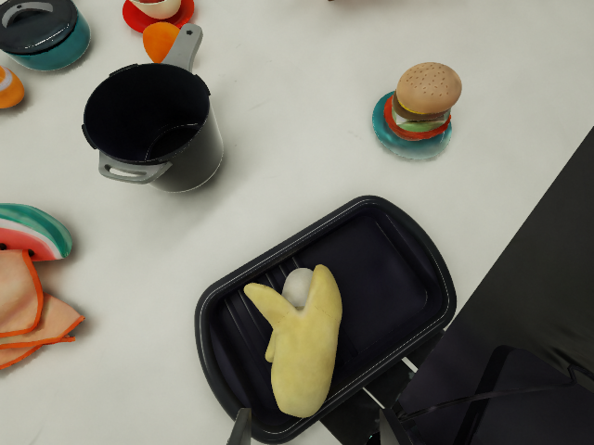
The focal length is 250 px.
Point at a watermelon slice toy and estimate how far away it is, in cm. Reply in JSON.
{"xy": [38, 237], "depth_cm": 25.0}
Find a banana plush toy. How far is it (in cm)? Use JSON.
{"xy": [303, 340], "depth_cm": 20.3}
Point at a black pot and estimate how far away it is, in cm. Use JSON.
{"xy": [177, 123], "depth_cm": 32.3}
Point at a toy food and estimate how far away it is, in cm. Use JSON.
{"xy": [429, 125], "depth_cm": 28.7}
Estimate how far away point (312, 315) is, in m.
0.210
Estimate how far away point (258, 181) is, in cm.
30.7
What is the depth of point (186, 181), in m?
0.270
